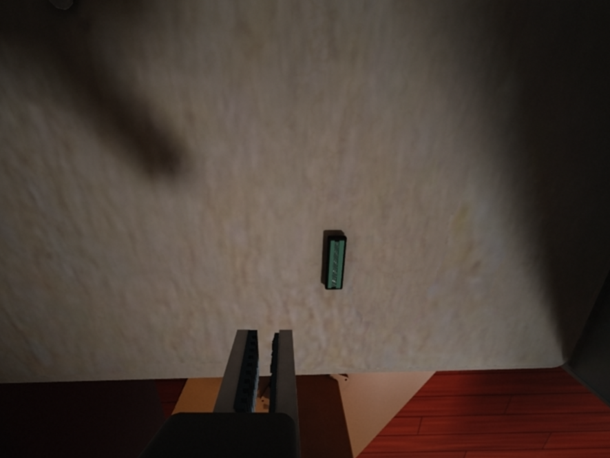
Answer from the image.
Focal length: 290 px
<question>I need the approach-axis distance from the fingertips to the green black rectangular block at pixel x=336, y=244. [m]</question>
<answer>about 0.075 m</answer>
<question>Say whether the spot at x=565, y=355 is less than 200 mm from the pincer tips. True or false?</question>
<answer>false</answer>
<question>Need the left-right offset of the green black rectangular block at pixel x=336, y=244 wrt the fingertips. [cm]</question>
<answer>right by 4.2 cm</answer>
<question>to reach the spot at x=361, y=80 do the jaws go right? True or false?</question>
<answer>true</answer>
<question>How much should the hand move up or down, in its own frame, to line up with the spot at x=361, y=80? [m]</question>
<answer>up by 0.116 m</answer>
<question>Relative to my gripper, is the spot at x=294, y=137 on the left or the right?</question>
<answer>right</answer>
